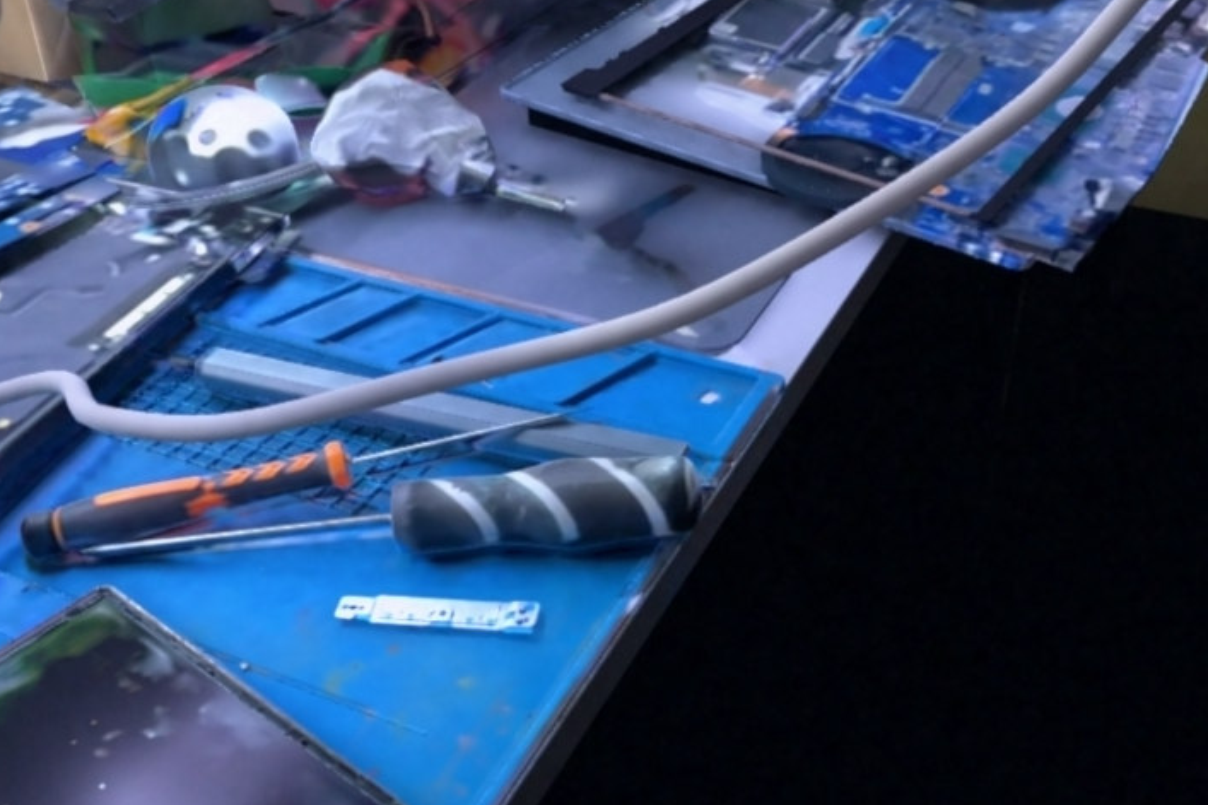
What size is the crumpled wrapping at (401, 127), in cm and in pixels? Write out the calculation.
Actual size ≈ 7.2 cm
Edges: (317, 124), (486, 131)
Size in the image = √((486 - 317)² + (131 - 124)²) = 169 px
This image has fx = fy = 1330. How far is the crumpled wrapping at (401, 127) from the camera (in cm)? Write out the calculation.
Distance from the camera = focal length × actual size / size in the image = 1330 × 7.2 / 169 = 56.7 cm
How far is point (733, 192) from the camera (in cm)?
57.7
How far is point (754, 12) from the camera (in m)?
0.673
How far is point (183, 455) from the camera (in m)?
0.443
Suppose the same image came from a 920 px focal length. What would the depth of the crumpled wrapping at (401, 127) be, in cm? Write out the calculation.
Distance from the camera = focal length × actual size / size in the image = 920 × 7.2 / 169 = 39.2 cm
